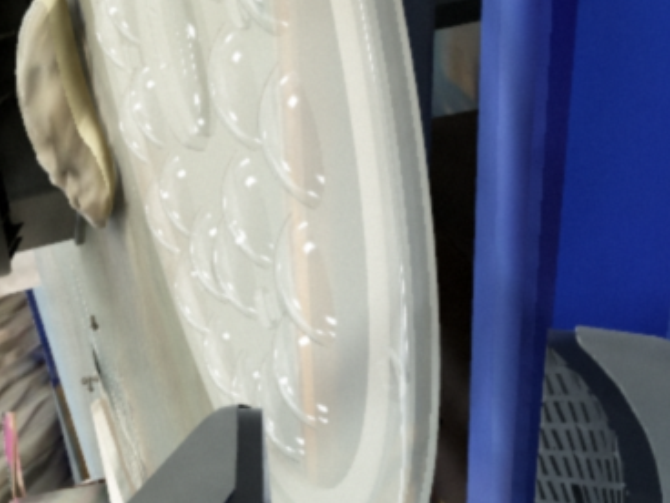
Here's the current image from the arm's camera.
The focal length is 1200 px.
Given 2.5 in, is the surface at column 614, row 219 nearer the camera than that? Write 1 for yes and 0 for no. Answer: 0
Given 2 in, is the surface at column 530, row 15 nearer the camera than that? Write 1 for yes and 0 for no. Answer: 0
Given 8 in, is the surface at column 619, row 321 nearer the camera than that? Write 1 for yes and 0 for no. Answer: 1
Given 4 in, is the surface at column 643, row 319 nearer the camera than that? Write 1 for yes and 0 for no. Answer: 0
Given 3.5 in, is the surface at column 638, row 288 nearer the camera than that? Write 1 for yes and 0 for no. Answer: 0
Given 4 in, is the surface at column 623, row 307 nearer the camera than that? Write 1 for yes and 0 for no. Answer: 0
